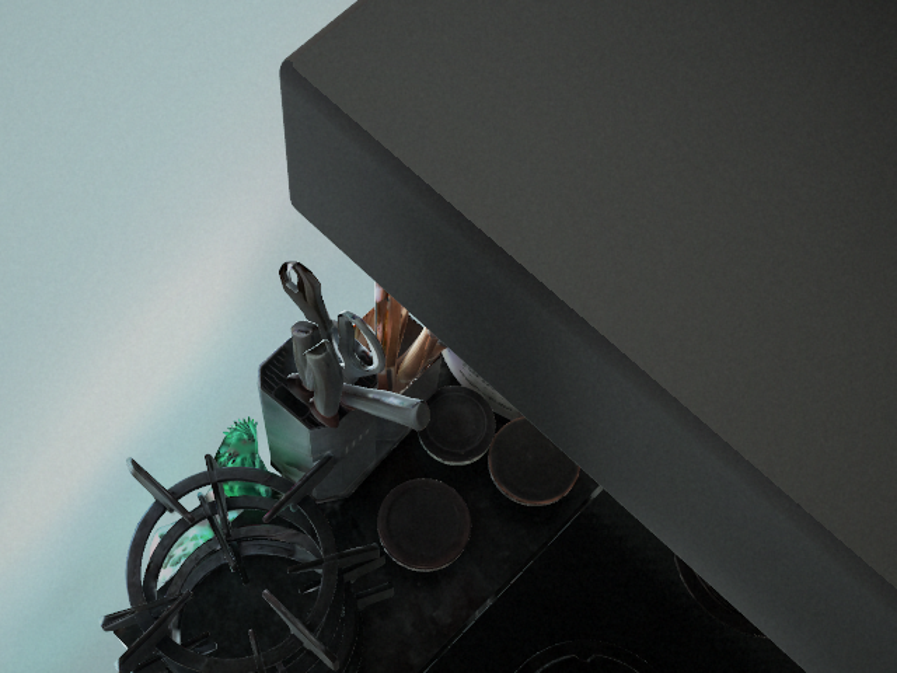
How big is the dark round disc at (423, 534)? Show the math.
Actual span ≈ 8.1 cm
Edges: (423, 478), (423, 571)
Span in pixels = 571 - 478 = 93 px
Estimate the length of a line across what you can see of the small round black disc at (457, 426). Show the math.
Actual span ≈ 7.1 cm
Edges: (447, 464), (468, 388)
Span in pixels = sqrt((468 - 447)^2 + (464 - 388)^2) = 79 px
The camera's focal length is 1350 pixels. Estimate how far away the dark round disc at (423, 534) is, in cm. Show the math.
Depth = focal length * actual span / span in pixels = 1350 * 8.1 / 93 = 117.6 cm
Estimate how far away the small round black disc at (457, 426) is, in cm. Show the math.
Depth = focal length * actual span / span in pixels = 1350 * 7.1 / 79 = 121.3 cm
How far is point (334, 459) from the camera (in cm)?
109.1
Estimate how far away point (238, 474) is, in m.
1.09
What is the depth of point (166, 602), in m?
1.04
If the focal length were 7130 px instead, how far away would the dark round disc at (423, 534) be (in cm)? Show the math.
Depth = focal length * actual span / span in pixels = 7130 * 8.1 / 93 = 621.0 cm
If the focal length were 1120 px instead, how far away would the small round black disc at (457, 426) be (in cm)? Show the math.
Depth = focal length * actual span / span in pixels = 1120 * 7.1 / 79 = 100.7 cm
